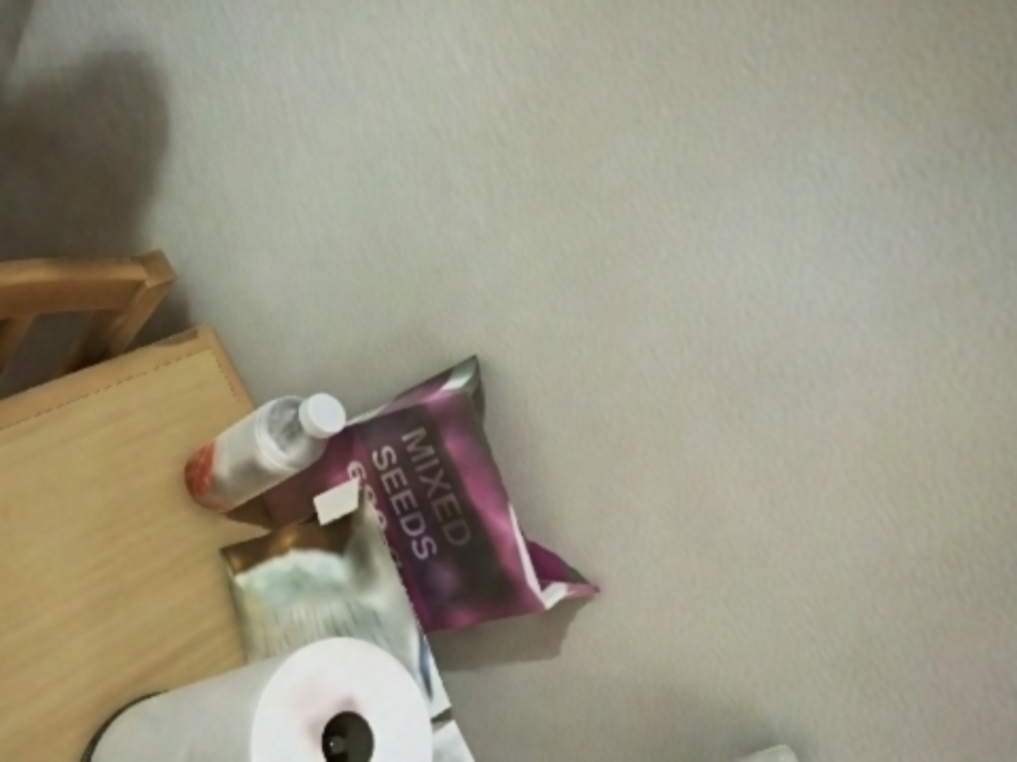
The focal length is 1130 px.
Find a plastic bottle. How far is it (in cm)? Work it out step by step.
Position in the image: (219, 468)
Edges: (243, 417), (285, 480)
Size in pixels = sqrt((285 - 243)**2 + (480 - 417)**2) = 76 px
Actual size ~ 6.6 cm
Distance = focal length * actual size / size in pixels = 1130 * 6.6 / 76 = 98.1 cm
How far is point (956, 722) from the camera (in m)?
0.792
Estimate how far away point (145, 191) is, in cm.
114.7
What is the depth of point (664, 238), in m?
0.802
